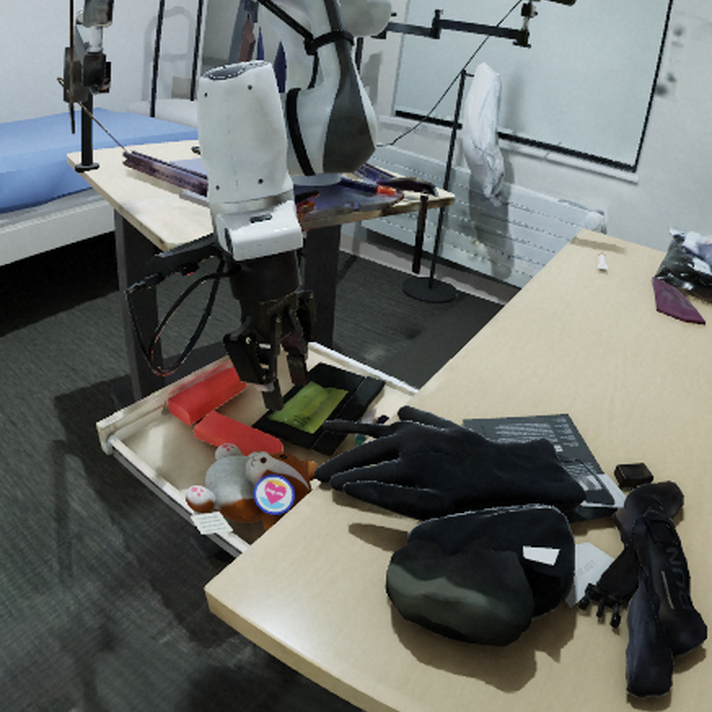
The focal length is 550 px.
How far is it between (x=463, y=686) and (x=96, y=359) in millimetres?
1890

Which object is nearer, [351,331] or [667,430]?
[667,430]

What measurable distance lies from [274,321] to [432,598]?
326 millimetres

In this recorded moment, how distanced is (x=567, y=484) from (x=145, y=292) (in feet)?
3.29

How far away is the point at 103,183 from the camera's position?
1.02m

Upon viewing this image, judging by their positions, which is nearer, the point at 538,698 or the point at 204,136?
the point at 538,698

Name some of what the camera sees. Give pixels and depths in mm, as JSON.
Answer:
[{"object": "black glove", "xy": [442, 483], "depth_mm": 427}, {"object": "plush toy", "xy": [251, 494], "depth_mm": 514}, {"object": "crumpled plastic bag", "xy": [711, 290], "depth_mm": 887}]

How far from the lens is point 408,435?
47.4 cm

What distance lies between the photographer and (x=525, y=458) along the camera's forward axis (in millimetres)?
466

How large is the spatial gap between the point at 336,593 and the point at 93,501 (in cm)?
120.9

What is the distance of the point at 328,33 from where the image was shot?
20.08 inches

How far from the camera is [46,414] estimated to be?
1.60m

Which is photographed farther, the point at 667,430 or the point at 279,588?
the point at 667,430

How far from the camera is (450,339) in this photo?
226.1 centimetres

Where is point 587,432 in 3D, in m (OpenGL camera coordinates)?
(0.248, -0.089, -0.559)

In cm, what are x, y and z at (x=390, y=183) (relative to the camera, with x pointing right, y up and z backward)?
(6.3, 33.7, -103.5)

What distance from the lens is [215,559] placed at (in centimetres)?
125.4

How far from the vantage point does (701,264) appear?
3.140ft
